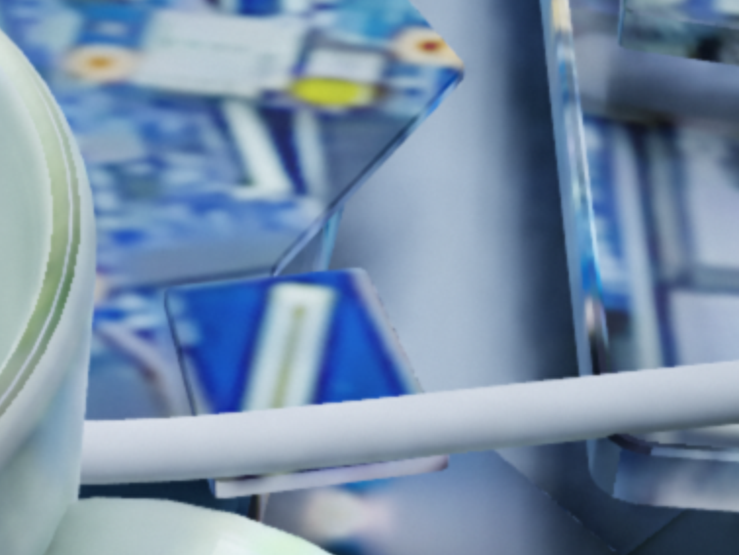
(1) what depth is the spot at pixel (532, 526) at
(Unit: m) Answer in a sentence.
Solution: The spot at pixel (532, 526) is at a depth of 0.446 m.
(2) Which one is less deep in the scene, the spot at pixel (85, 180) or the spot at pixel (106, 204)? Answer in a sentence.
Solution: In the depth comparison of the spot at pixel (85, 180) and the spot at pixel (106, 204), the closer one is the spot at pixel (85, 180).
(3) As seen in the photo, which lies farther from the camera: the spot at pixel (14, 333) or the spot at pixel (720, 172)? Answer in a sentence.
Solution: Checking the spot at pixel (14, 333) against the spot at pixel (720, 172), the farther from the camera turns out to be the spot at pixel (720, 172).
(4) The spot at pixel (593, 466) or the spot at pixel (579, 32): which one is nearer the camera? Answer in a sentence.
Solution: Depth-wise, of the spot at pixel (593, 466) and the spot at pixel (579, 32), the nearer is the spot at pixel (593, 466).
